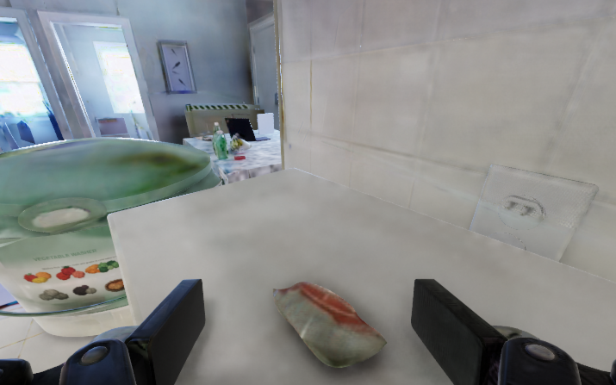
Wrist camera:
From the camera, how far is the small red green wedge located at x=316, y=323 in inches?

4.2

For this photo, is point x=376, y=107 or point x=281, y=83 closer to the camera?

point x=376, y=107

In terms of depth, which comes first from the camera: point x=130, y=146 or point x=529, y=255?

point x=529, y=255

